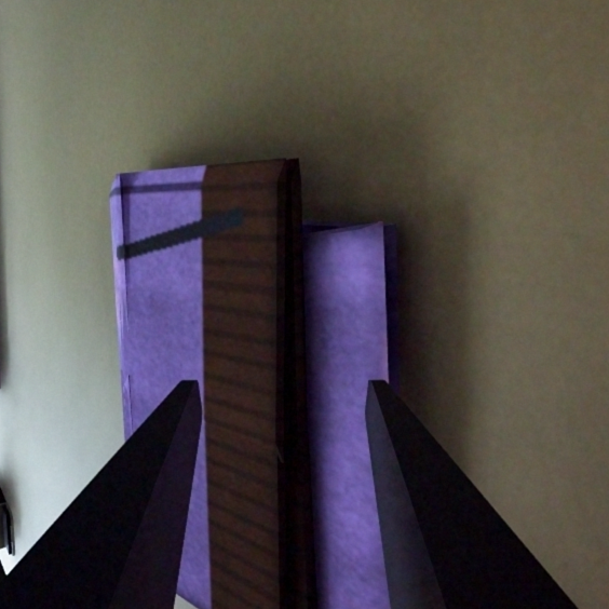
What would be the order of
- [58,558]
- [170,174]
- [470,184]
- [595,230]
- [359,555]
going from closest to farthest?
[58,558], [595,230], [470,184], [359,555], [170,174]

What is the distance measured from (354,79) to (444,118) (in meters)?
0.035

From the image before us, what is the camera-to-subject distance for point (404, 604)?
86 millimetres

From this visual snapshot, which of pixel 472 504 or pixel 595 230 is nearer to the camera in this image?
pixel 472 504

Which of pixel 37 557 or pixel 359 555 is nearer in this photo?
pixel 37 557

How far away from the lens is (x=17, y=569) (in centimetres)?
6.9

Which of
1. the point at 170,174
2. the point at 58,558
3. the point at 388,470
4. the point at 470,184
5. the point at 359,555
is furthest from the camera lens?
the point at 170,174

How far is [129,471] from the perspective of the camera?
0.277 ft

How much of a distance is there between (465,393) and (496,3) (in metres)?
0.087

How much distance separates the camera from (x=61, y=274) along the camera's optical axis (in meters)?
0.430

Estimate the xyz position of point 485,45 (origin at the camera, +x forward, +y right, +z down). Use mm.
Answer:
(141, 40, -57)

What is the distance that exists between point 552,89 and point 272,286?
3.18 inches

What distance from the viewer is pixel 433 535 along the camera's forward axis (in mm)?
75

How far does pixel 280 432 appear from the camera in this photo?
17.4cm

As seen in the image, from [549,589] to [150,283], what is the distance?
16.6 cm

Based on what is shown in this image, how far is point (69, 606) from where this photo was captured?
0.065 metres

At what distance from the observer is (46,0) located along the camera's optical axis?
1.286ft

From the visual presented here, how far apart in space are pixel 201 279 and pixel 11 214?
41.2 cm

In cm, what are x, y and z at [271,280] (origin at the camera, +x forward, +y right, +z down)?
(17.0, -0.9, -0.6)

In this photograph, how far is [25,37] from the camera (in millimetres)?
440

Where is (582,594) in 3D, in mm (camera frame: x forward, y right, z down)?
(134, 59, 61)

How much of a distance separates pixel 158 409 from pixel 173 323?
107 millimetres

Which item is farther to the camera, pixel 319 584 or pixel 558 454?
pixel 319 584
